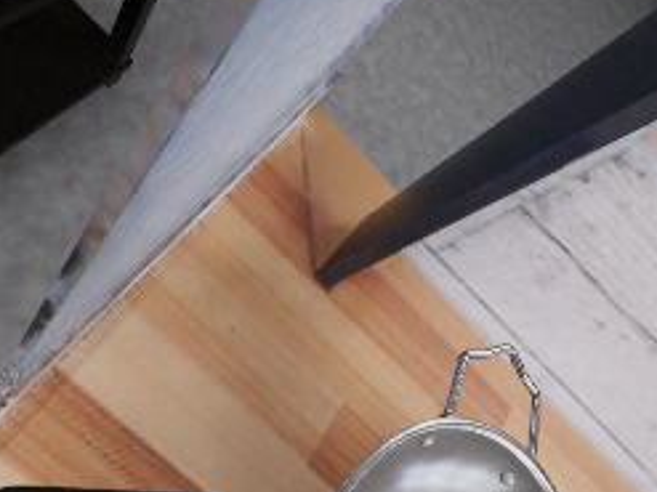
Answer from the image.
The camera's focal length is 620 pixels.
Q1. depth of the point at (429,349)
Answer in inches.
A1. 11.0 inches from the camera.

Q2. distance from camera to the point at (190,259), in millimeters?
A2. Approximately 232 millimeters.

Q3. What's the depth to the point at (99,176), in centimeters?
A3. The point at (99,176) sits about 80.3 centimeters away.

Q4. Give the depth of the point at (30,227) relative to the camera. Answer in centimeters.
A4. The camera is 73.1 centimeters from the point at (30,227).

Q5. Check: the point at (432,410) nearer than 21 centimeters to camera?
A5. No

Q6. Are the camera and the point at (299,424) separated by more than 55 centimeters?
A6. No

